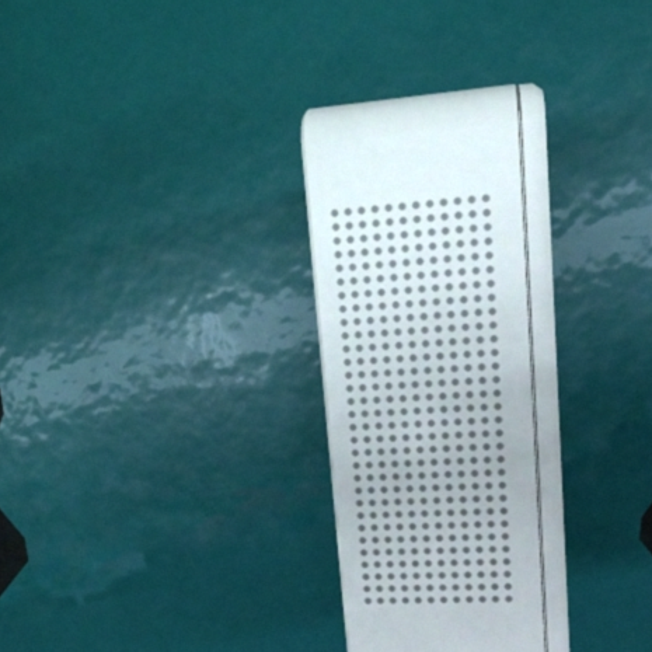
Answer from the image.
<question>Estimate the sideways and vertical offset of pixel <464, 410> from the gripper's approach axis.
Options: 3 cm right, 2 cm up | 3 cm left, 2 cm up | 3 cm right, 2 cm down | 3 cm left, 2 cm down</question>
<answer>3 cm right, 2 cm down</answer>
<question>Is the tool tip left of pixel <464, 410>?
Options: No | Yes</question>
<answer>Yes</answer>
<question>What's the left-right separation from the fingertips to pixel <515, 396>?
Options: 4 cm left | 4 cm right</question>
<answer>4 cm right</answer>
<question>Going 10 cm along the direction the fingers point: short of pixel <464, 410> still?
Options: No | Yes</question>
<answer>No</answer>
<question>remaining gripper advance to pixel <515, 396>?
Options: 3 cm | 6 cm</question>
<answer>6 cm</answer>
